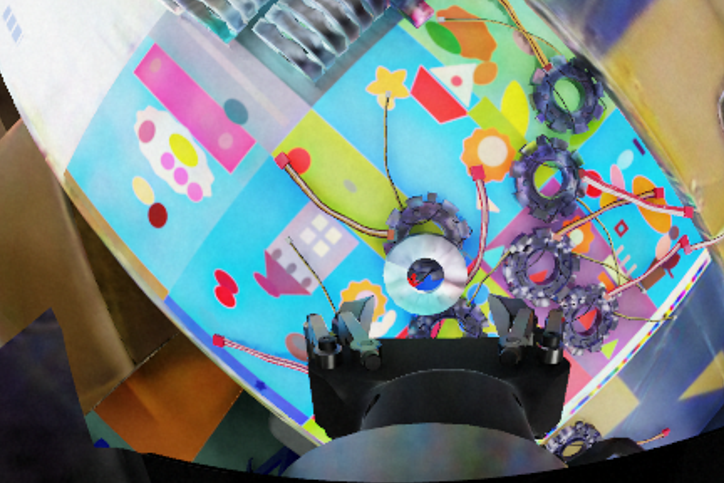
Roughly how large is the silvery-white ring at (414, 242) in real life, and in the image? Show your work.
Physical size ≈ 6.1 cm
Edge pixels: (425, 231), (425, 314)
Size in the image = 314 - 231 = 83 px
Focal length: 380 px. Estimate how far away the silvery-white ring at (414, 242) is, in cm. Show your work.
Depth = focal length · physical size / size in the image = 380 · 6.1 / 83 = 27.9 cm
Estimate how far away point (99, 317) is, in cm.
40.9
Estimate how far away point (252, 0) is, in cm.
20.7
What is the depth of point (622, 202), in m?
0.28
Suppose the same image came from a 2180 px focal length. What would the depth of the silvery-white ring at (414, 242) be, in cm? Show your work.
Depth = focal length · physical size / size in the image = 2180 · 6.1 / 83 = 160.2 cm
